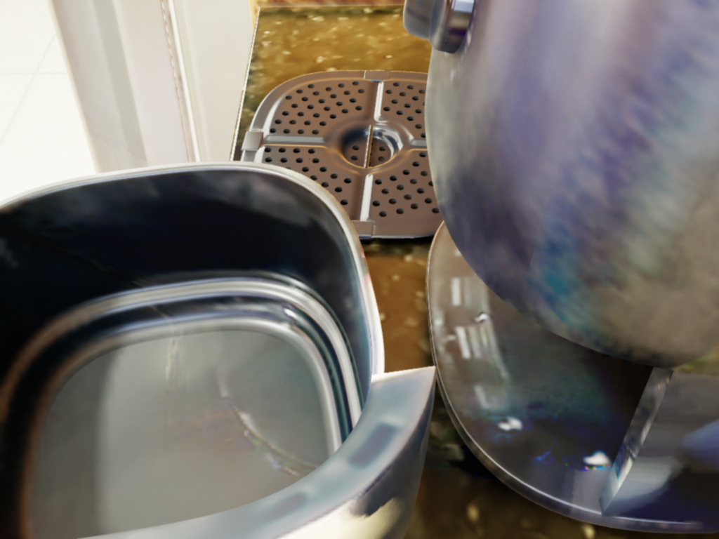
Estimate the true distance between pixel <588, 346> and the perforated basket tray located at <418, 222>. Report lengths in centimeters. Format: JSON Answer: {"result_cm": 22.0}
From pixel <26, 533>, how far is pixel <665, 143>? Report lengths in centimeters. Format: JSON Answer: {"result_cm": 29.7}
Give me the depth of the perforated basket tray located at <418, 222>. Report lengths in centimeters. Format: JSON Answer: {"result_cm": 45.6}
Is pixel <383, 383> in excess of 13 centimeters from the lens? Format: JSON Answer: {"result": true}
